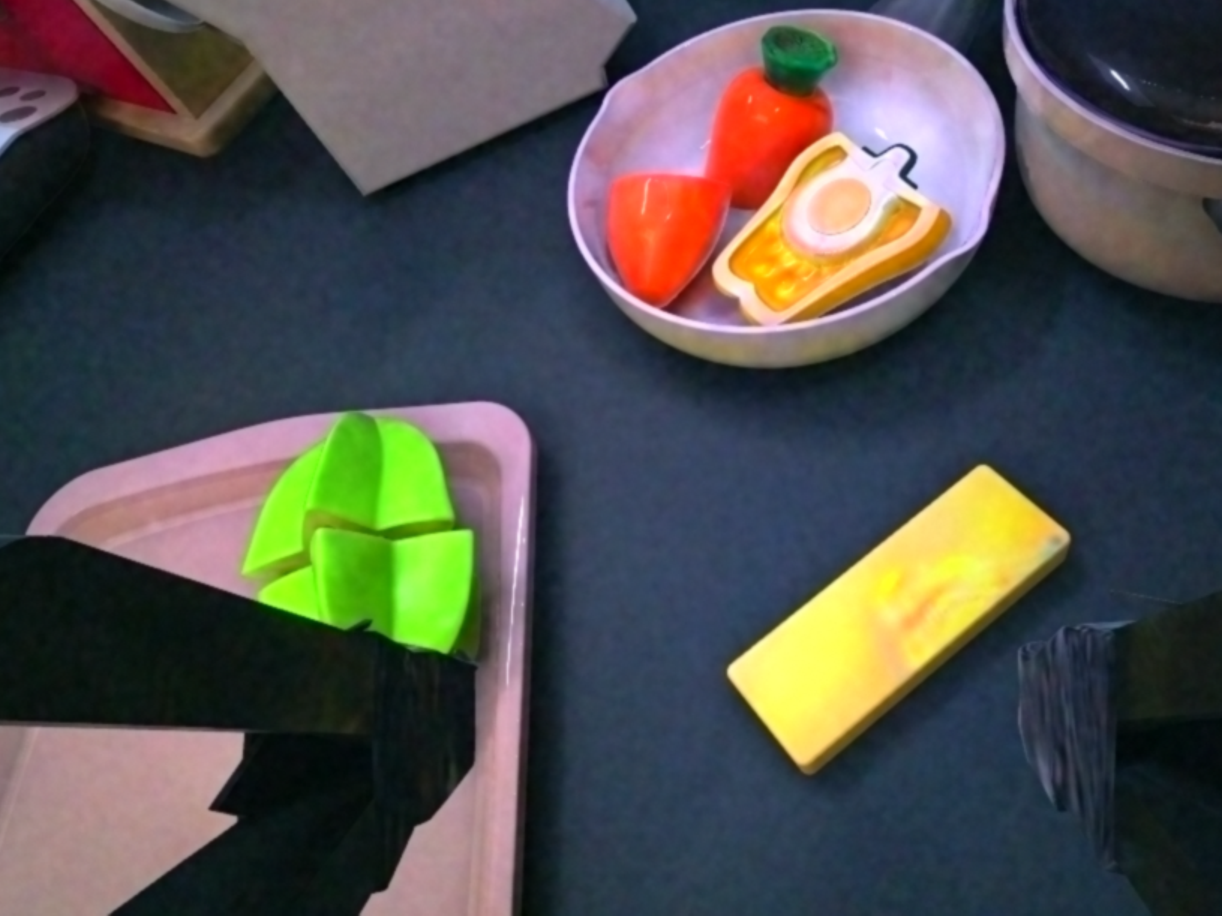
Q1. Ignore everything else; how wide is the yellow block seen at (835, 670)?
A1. 2.8 cm

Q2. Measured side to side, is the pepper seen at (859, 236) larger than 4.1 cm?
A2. yes

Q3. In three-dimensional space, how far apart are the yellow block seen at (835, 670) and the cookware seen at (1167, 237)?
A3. 12.3 cm

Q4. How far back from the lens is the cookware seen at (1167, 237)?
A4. 21.2 cm

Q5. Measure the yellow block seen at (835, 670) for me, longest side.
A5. 7.6 cm

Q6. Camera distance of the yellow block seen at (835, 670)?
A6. 19.7 cm

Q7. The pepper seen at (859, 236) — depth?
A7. 23.5 cm

